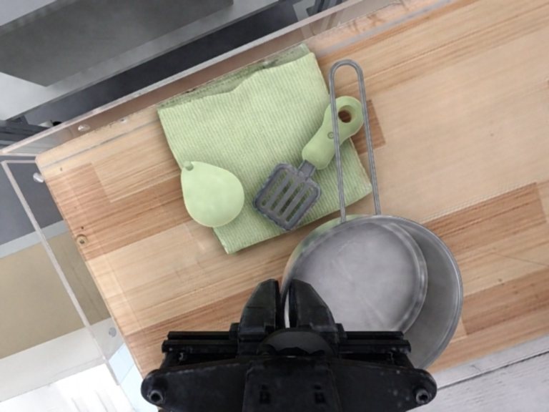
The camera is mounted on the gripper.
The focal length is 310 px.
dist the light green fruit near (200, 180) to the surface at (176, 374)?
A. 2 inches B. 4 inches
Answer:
B
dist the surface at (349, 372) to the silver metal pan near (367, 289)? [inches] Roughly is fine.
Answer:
4 inches
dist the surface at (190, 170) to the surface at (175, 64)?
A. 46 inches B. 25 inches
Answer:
B
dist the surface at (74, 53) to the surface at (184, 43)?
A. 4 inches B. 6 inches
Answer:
B
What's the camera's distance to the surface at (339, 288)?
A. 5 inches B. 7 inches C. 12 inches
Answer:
B
